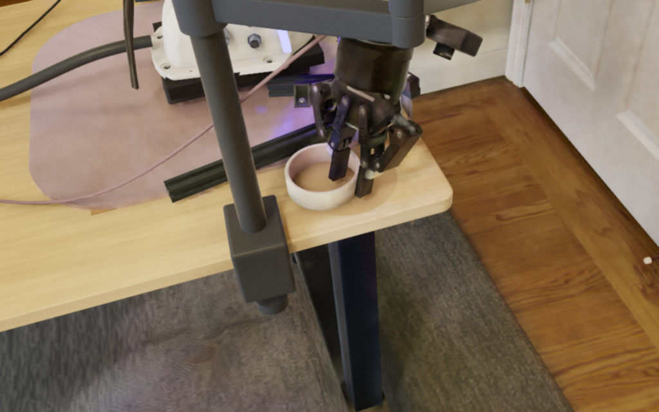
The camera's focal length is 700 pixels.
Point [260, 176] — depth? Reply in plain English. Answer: The depth is 2.7 feet.
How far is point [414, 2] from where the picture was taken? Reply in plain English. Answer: Maybe 1.6 feet.
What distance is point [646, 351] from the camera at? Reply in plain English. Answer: Roughly 4.9 feet from the viewpoint.
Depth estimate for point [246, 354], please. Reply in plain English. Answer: The camera is 5.2 feet from point [246, 354].
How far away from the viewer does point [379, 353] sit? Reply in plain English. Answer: Looks like 4.1 feet.
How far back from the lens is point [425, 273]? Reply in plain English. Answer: Looks like 5.5 feet.
